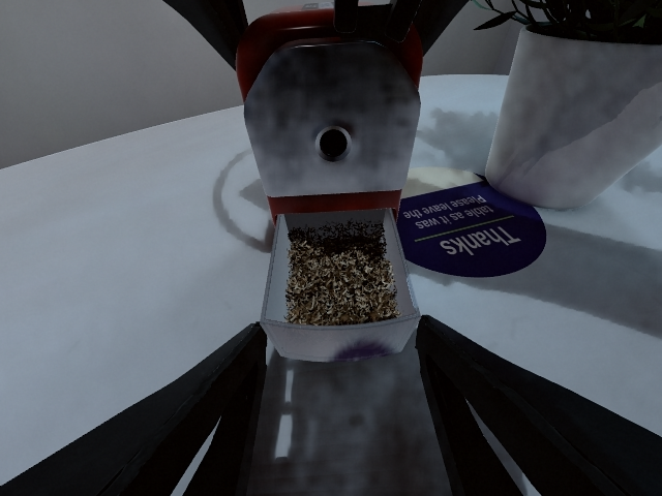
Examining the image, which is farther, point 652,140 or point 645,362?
point 652,140

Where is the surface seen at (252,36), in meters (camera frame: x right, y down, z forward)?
(-0.023, -0.062, 0.072)

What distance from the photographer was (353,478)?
88mm

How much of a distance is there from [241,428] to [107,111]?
1.662ft

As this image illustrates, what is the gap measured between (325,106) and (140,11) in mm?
441

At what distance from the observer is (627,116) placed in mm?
125

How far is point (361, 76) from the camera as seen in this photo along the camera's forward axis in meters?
0.07

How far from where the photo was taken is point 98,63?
33.9 centimetres

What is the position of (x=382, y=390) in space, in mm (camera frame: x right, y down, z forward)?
(22, 62, 107)

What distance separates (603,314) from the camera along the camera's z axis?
0.13 m

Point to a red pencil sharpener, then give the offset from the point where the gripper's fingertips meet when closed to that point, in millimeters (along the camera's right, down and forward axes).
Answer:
[347, 145], offset (2, -67, -12)

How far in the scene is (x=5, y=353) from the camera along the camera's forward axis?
0.12 meters

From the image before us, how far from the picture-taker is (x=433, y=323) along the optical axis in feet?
0.27

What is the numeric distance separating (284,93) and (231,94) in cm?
43.9

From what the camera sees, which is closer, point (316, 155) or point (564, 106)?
point (316, 155)

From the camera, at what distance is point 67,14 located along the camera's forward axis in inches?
11.91

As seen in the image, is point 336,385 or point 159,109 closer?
point 336,385

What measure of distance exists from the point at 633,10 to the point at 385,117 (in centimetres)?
12.4
